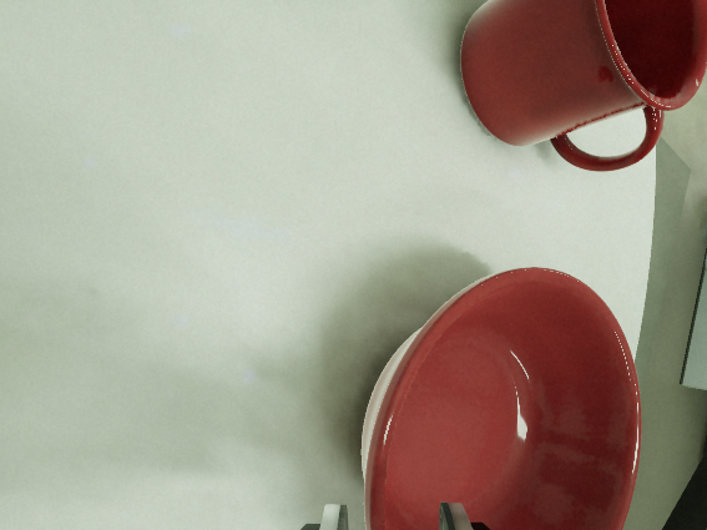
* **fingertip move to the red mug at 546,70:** Right 71 millimetres, up 176 millimetres, forward 54 millimetres.
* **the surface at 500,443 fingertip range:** 126 millimetres.
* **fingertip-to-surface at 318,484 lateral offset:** Left 31 millimetres.
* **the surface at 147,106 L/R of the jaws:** Left.
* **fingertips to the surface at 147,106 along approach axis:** 19 millimetres.
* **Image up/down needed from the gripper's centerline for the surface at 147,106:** Up.
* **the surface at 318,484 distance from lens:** 196 millimetres.
